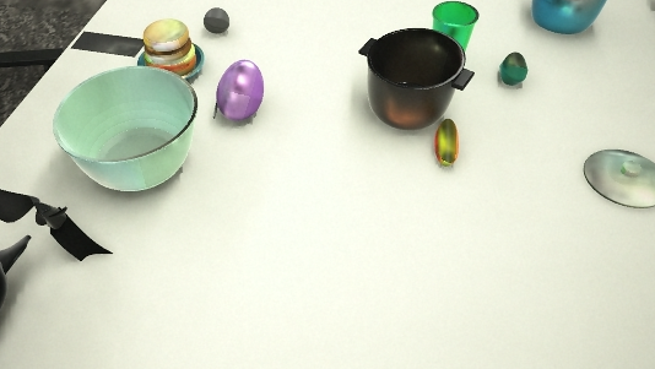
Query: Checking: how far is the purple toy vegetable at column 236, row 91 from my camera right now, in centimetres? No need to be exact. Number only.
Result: 74
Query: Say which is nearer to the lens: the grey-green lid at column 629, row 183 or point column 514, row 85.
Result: grey-green lid at column 629, row 183
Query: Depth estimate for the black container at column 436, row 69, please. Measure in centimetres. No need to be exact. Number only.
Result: 81
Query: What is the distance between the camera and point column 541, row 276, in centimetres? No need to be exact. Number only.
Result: 63
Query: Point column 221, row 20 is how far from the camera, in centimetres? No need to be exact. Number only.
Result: 89
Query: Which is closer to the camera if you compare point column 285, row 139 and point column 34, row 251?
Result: point column 34, row 251
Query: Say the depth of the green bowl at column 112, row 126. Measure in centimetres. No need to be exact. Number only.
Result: 74
